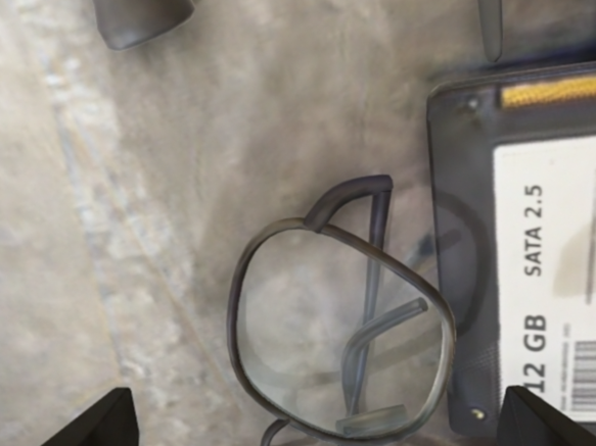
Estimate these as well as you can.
What's the range from the camera to the dark framed eyeglasses at column 353, row 353 in mm? Answer in JSON.
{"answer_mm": 118}
Work out how far pixel column 109, row 203 is from the camera's viewpoint. Report lengths in mm. Answer in JSON.
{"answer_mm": 105}
How much is the distance from pixel column 337, row 22 to the dark framed eyeglasses at column 353, row 353 in mm? Answer in JSON.
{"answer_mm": 67}
I want to know how far pixel column 337, row 22 is from the camera. Report lengths in mm. Answer in JSON.
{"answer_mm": 100}
